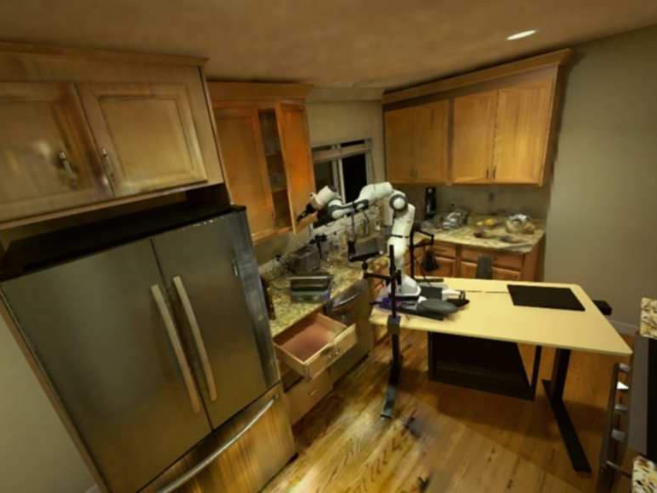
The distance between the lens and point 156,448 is 1.21 meters.
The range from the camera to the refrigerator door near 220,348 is 1.38 meters.
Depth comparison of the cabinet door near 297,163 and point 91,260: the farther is the cabinet door near 297,163.
